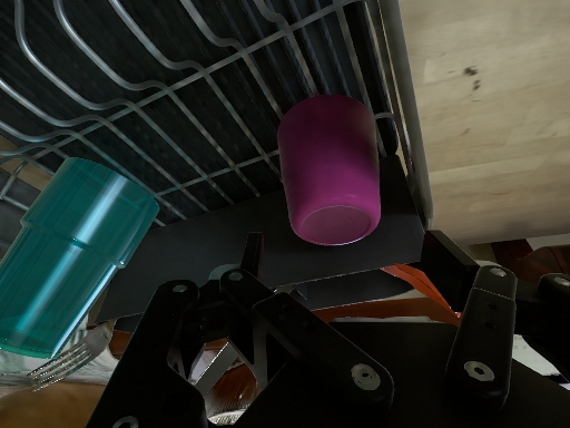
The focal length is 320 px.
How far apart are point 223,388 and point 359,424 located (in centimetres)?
43.8

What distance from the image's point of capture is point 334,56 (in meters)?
0.219

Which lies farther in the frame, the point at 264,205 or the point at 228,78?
the point at 264,205

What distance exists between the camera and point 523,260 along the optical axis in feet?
1.391

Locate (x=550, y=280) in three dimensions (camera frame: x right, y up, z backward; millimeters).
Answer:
(90, -23, -110)

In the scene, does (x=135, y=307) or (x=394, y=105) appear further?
(x=135, y=307)

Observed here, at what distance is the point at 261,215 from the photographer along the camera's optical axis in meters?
0.291

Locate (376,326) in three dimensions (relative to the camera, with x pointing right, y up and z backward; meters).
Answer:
(0.027, -0.033, -0.094)

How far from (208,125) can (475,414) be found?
25.5cm

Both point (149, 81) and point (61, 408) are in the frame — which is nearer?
point (149, 81)

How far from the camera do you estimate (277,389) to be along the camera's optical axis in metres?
0.075

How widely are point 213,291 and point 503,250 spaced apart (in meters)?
0.516

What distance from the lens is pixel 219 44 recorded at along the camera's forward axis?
168 millimetres

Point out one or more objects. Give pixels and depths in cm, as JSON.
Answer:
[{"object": "fork", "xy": [97, 346], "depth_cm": 30.0}, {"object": "purple cup", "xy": [321, 143], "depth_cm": 20.1}]

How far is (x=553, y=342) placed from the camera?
4.42 inches

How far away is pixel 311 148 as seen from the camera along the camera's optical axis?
0.202 metres

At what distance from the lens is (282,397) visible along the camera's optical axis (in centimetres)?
7.3

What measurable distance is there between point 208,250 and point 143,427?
0.234 m
